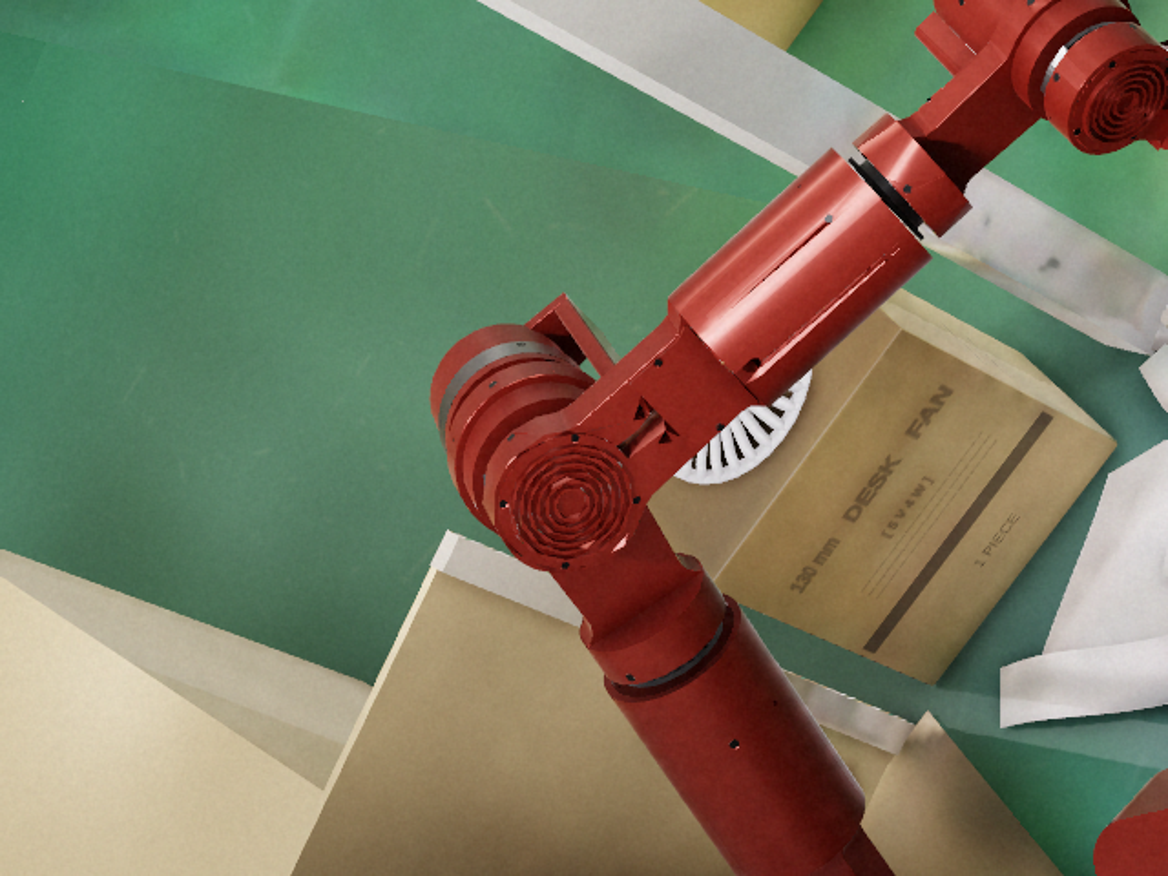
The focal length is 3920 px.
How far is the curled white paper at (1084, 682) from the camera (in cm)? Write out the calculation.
Real size ≈ 3.8 cm
Endpoints: (1079, 649), (1089, 715)
Size in the image = √((1089 − 1079)² + (715 − 649)²) = 67 px
Distance = focal length × real size ÷ size in the image = 3920 × 3.8 ÷ 67 = 222.3 cm
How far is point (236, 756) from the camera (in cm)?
200.9
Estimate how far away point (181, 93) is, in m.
2.84
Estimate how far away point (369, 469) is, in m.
2.58
